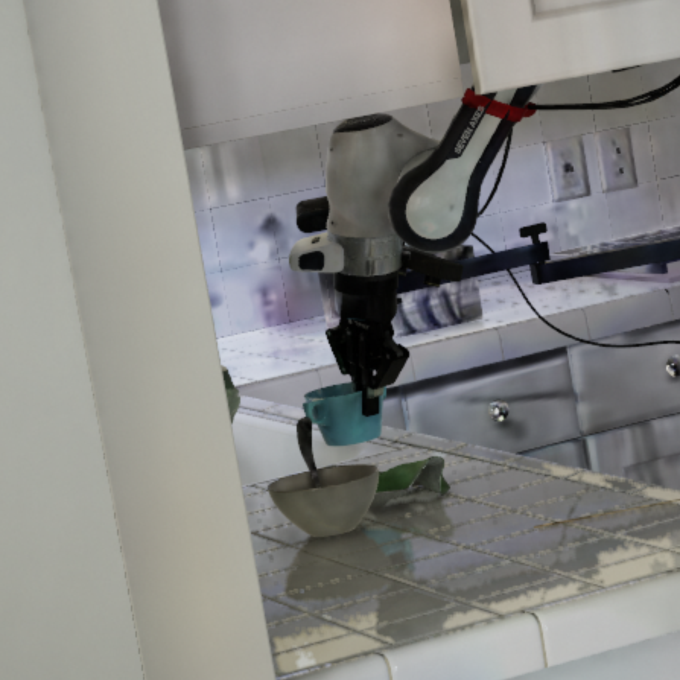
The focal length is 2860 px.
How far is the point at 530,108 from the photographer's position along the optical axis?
3.177 metres

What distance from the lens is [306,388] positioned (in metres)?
4.422

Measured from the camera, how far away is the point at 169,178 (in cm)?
242.4

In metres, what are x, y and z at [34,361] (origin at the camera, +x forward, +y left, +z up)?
(2.385, 0.255, -0.018)

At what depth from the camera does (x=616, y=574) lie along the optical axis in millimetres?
2736

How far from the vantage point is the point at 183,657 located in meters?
2.453

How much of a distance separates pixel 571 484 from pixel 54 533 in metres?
0.948

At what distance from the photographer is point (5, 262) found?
2.371 meters

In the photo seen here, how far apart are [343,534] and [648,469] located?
64.18 inches

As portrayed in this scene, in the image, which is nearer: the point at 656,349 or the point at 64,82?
the point at 64,82

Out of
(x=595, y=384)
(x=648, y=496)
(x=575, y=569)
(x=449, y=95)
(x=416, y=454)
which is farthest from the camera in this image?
(x=595, y=384)

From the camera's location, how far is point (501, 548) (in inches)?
115.61

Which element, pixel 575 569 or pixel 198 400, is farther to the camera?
pixel 575 569

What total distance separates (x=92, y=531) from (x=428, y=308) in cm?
227.5

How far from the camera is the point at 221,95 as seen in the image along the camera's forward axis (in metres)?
2.483

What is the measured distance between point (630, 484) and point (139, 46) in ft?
3.170

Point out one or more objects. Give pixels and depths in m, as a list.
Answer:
- green cloth [435,481]: 3.265 m
- grey bowl [341,514]: 3.119 m

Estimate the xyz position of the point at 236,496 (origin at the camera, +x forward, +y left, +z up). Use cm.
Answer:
(246.4, 8.9, -13.5)
